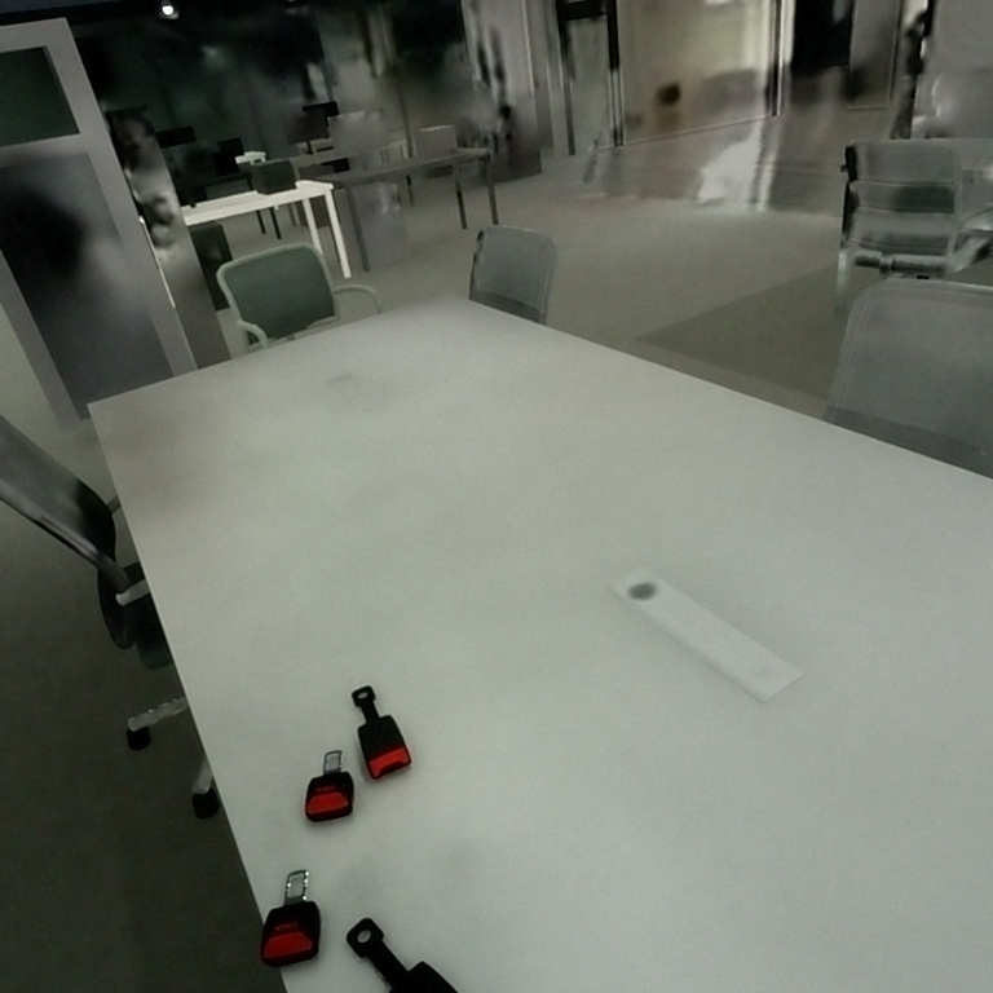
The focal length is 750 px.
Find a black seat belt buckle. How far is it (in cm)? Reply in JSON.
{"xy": [379, 736], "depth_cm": 88.5}
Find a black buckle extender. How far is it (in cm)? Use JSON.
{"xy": [334, 797], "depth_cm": 82.3}
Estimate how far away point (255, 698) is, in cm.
101.7
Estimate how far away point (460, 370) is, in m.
1.980
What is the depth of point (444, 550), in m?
1.262
